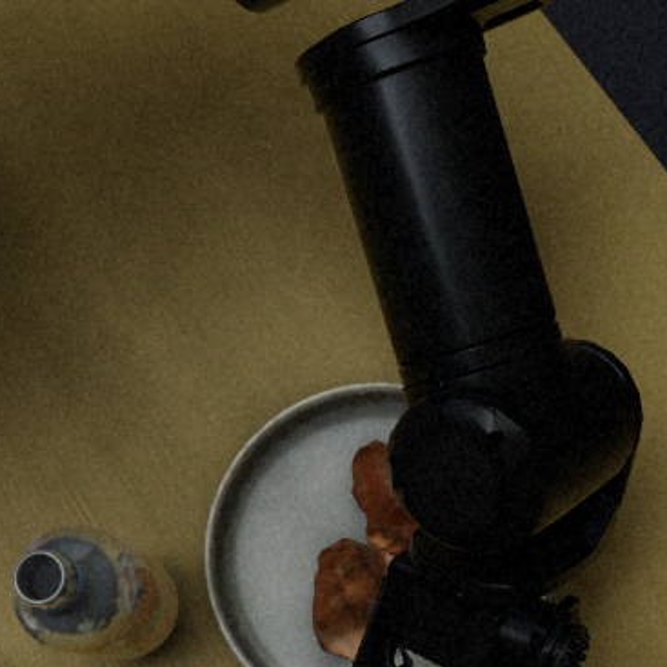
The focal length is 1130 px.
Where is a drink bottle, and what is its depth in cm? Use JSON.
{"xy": [91, 593], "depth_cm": 55.0}
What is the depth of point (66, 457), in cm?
73.2
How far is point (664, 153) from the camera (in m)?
1.507
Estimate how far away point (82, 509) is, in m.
0.724
